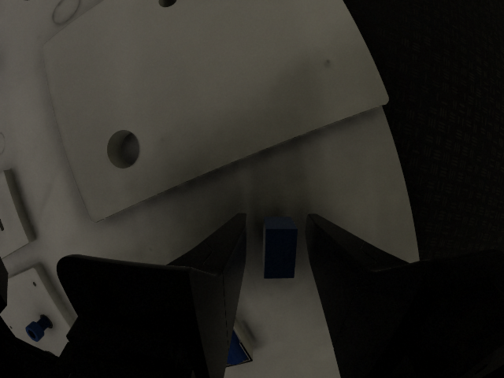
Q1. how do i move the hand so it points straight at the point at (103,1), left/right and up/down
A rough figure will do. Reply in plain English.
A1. The end effector points straight at the point at (103,1) after shifting 9 centimeters left and 11 centimeters up.

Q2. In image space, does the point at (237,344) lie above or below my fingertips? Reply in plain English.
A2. The point at (237,344) appears below the fingertips in the image.

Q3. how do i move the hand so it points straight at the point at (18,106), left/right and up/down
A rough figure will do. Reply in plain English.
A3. The end effector points straight at the point at (18,106) after shifting 16 centimeters left and 6 centimeters up.

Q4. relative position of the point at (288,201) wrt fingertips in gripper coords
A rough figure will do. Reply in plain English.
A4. Along the gripper's own axes, the point at (288,201) is offset from the fingertips by 1 centimeter right, 1 centimeter up and 1 centimeter forward.

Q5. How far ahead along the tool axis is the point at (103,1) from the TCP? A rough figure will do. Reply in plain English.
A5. Looking down the gripper's axis, the fingertips are behind the point at (103,1) by 2 centimeters.

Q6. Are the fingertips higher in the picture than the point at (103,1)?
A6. No.

